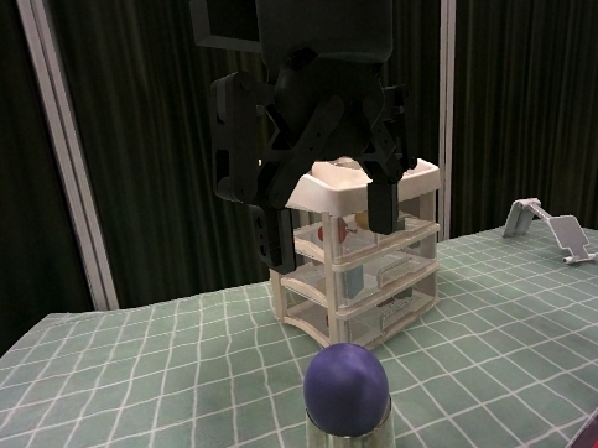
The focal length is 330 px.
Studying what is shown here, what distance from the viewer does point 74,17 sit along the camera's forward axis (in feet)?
1.897

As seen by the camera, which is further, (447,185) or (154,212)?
(447,185)

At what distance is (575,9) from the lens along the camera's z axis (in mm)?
920

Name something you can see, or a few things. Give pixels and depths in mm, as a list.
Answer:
- purple ball [354,409]: 209 mm

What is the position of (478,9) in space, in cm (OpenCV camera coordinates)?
(53.3, -63.6, 92.9)

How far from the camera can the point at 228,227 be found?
0.824 meters

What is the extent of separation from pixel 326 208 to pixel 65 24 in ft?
1.825

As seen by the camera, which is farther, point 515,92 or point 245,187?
point 515,92

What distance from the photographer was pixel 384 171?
9.06 inches

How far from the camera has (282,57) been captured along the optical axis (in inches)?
6.49

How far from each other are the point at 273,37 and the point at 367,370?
208 millimetres

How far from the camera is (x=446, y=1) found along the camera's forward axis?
92.5 centimetres

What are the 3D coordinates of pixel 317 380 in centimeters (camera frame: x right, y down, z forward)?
(1.3, 10.5, 22.3)

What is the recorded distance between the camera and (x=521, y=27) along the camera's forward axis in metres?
0.937

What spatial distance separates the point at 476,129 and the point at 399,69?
318 mm

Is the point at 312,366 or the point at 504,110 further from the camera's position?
the point at 504,110

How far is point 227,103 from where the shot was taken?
0.153 metres

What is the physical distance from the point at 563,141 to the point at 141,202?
124.9 cm
